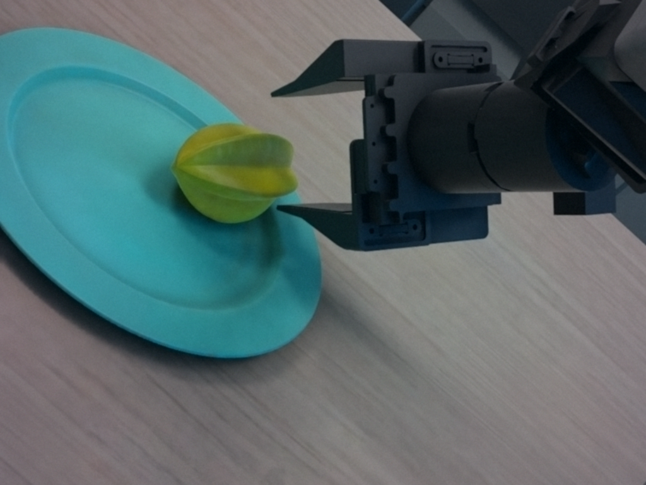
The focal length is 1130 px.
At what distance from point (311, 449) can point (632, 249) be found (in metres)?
0.60

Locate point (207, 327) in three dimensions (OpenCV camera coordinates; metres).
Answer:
(-0.063, 0.046, 0.612)

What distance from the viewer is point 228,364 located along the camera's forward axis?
62.6 cm

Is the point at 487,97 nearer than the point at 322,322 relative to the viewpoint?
Yes

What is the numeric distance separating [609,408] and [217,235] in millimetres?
369

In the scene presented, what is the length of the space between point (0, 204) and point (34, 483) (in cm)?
15.0

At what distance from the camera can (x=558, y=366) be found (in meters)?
0.87

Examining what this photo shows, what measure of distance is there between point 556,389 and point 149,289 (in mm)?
361

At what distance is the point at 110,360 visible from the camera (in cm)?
57.0

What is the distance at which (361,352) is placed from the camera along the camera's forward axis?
714 millimetres

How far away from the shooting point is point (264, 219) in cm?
72.6

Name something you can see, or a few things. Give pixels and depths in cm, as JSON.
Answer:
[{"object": "yellow starfruit", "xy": [224, 160], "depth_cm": 66.1}]

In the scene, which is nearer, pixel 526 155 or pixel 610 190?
pixel 526 155

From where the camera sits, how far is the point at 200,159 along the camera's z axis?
65.2 cm

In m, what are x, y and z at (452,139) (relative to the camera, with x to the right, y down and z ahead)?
(0.066, -0.052, 0.573)

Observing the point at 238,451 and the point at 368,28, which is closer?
the point at 238,451

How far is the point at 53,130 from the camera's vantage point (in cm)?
64.8

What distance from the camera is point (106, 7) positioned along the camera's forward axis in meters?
0.79
